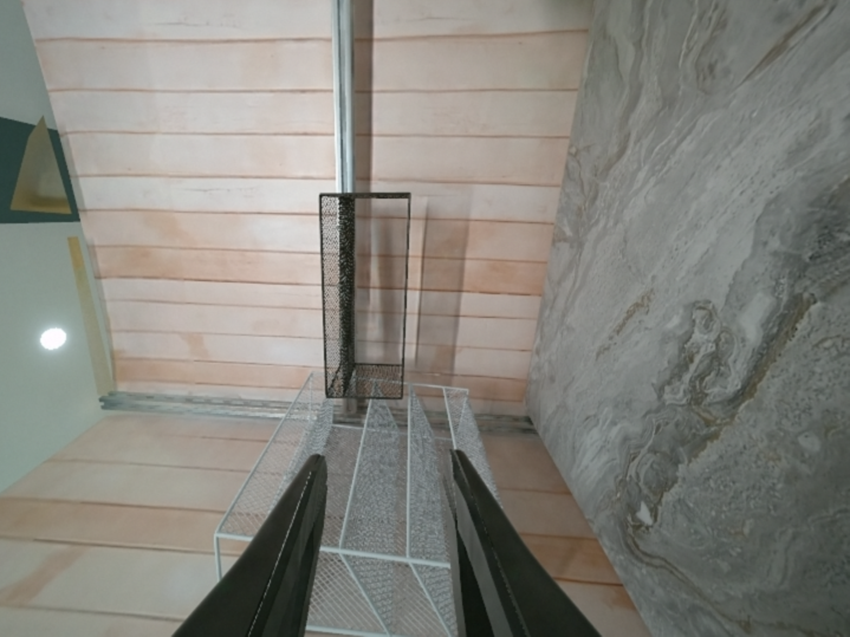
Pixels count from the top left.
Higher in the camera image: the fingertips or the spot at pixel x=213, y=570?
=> The fingertips.
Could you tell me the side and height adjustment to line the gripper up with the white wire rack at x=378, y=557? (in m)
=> 0.011 m left and 0.254 m down.
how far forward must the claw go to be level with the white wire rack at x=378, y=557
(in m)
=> Approximately 0.083 m.
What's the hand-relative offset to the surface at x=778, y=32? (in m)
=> 0.272 m right, 0.164 m up and 0.197 m forward.
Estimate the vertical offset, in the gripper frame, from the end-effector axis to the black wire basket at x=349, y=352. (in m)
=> 0.231 m down.
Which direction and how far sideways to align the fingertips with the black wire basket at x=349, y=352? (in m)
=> 0.074 m left.
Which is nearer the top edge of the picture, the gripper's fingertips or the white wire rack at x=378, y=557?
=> The gripper's fingertips.
